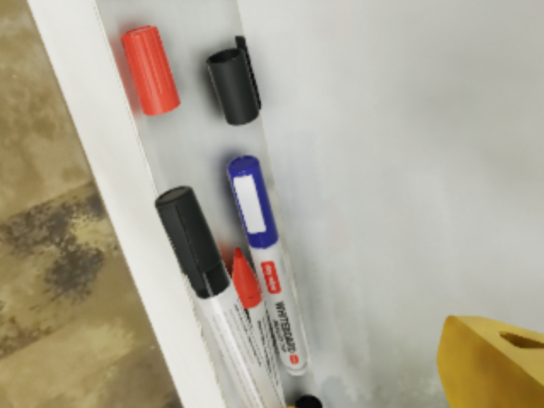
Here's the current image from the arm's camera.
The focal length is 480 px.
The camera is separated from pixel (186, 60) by 19.2 cm.
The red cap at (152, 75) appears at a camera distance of 17.2 cm.
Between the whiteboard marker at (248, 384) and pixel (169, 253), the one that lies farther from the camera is pixel (169, 253).
